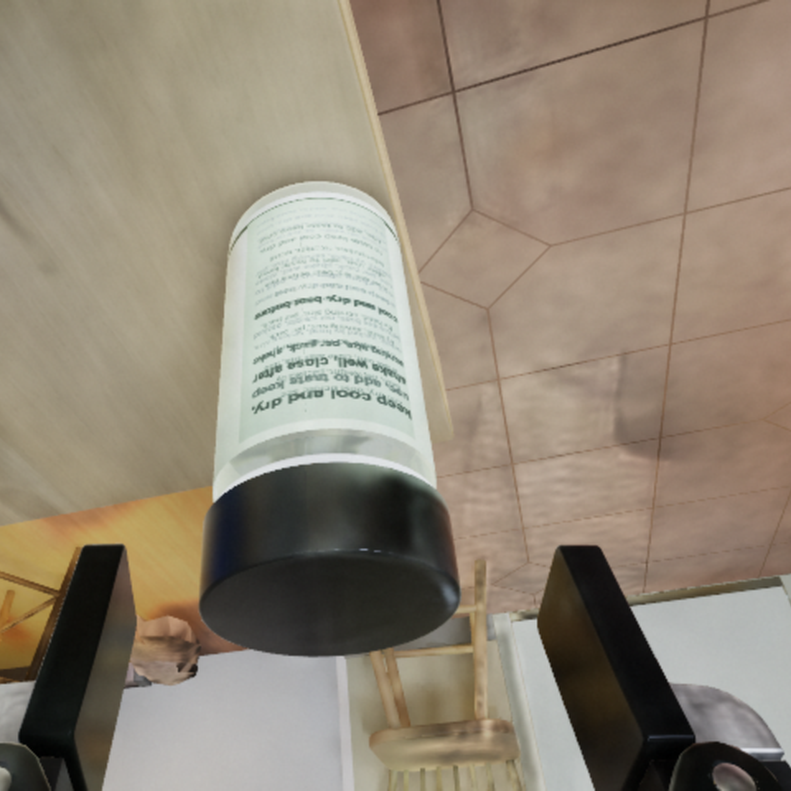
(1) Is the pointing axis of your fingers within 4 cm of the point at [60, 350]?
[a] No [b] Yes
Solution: a
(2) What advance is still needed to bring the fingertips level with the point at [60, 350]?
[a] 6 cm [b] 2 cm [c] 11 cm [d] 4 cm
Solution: c
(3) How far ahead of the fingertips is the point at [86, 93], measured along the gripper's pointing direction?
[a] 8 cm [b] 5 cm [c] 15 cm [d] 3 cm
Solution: a
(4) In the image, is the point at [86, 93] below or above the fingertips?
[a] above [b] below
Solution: a
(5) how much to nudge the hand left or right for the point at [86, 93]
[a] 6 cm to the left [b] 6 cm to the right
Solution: a
